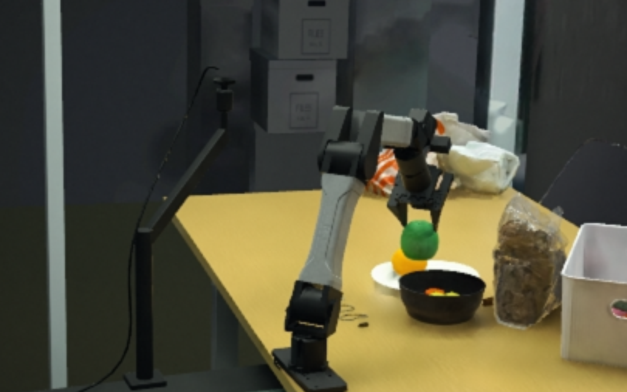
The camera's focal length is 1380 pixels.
**What's the range from the camera to the green apple near [423, 245]?**
Depth: 2.77m.

**What's the as-the-crow-flies distance from the green apple near [423, 245] to the black bowl near [415, 304]?**
About 0.18m.

**What's the straight distance from the spot at pixel [386, 118] over to the spot at pixel [603, 296]?**
0.50m or so.

**quick q: the spot at pixel [407, 261] farther from cam than the spot at pixel [386, 118]?**
Yes.

